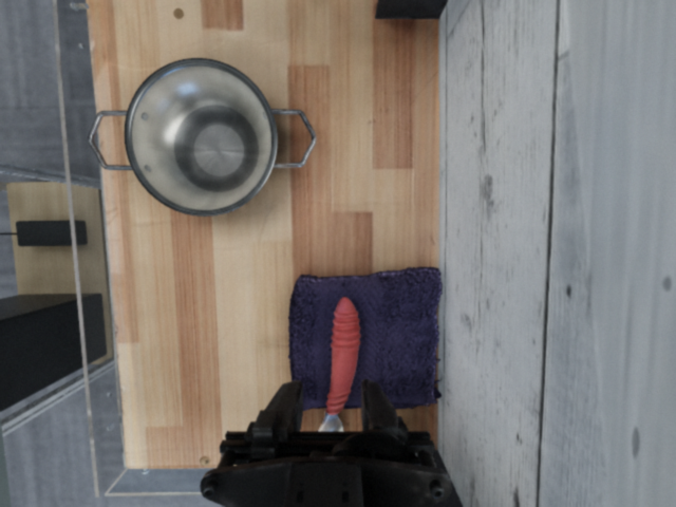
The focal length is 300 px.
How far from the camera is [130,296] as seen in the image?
0.758 ft

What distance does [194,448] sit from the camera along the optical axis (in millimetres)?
241

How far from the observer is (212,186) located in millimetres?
220

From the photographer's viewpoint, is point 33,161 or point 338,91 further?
point 33,161

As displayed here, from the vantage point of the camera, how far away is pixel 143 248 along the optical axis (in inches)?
8.97

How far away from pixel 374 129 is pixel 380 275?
0.107 metres

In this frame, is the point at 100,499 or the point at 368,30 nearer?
the point at 368,30

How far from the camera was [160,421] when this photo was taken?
240mm

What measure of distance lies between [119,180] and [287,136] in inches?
5.09

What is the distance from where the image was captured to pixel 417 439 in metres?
0.146

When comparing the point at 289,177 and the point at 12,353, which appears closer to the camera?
the point at 289,177

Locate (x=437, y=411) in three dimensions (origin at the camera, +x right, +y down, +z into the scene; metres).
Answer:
(0.079, 0.125, 0.238)

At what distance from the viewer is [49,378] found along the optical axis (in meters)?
0.609

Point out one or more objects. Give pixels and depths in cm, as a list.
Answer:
- spoon (348, 348): 20.4 cm
- silver metal container (185, 116): 21.4 cm

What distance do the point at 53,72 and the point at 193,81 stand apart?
95.4 centimetres

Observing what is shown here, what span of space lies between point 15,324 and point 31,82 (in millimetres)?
669

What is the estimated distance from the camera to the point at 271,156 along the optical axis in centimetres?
19.2

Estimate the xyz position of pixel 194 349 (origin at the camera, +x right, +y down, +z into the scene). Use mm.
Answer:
(-112, 75, 234)
